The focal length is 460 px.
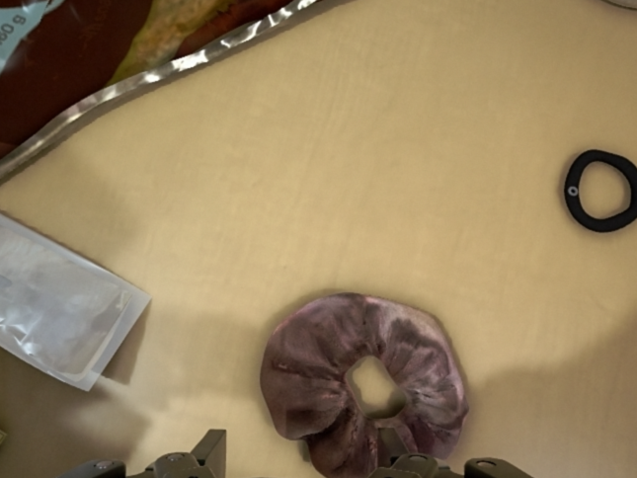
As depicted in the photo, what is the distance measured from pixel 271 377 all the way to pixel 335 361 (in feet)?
0.112

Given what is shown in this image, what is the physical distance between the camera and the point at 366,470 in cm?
22.4

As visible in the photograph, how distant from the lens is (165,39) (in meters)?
0.280

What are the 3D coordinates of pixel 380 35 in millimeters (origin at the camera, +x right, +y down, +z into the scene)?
(42, -138, 310)

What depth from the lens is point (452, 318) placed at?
26.2 cm

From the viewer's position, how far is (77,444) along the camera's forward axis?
237 millimetres

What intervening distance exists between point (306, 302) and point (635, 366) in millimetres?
190

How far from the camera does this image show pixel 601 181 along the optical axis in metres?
0.288

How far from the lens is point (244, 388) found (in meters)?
0.247

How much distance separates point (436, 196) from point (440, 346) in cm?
9.2

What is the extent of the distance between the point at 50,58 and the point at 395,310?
23.8 centimetres

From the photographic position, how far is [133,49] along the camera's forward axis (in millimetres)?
277

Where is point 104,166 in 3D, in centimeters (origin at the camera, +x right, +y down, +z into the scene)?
(-12.9, -4.4, 27.8)

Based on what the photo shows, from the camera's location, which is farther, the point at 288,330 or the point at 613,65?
the point at 613,65

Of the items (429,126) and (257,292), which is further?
(429,126)

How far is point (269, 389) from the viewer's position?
0.764 ft

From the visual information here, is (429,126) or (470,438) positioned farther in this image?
(429,126)
